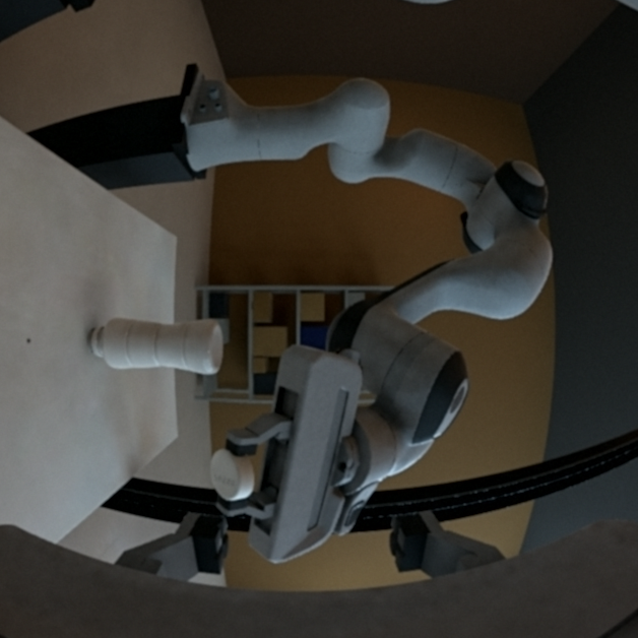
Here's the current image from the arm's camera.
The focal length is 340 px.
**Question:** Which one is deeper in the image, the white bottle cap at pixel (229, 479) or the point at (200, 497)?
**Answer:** point at (200, 497)

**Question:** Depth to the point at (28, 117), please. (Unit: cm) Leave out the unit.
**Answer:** 70.1

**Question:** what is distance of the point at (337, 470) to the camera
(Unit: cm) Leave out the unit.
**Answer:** 28.0

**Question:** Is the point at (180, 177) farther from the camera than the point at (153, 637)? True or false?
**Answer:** true

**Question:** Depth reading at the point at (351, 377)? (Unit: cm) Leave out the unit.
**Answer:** 28.1

